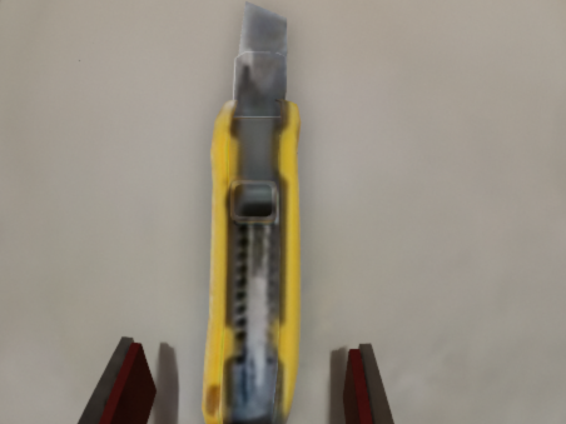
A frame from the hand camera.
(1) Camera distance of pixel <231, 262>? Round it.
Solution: 6 inches
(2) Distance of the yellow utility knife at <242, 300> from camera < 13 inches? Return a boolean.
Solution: True
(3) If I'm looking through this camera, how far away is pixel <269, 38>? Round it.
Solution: 6 inches
